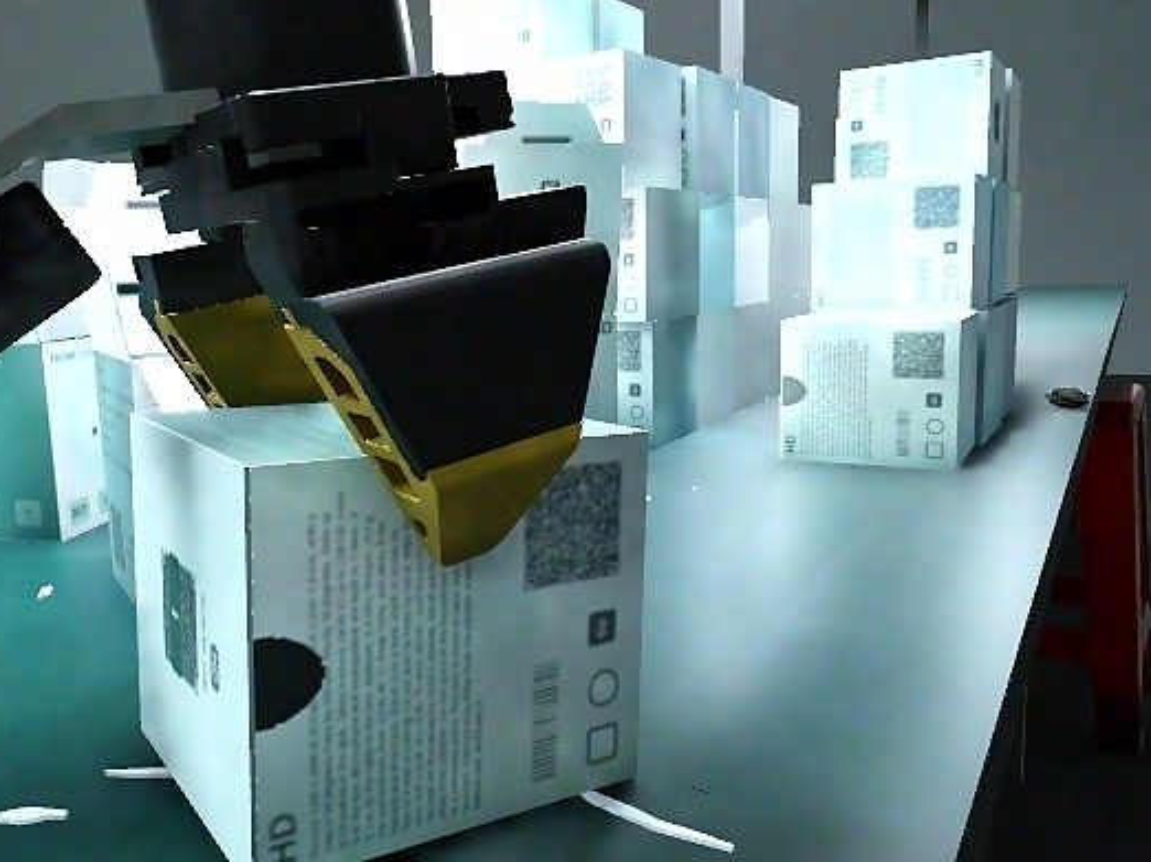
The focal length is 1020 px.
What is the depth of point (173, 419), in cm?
25.3
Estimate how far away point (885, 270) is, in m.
0.68
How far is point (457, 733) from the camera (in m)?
0.22
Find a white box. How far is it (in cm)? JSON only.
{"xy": [517, 653], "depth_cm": 22.8}
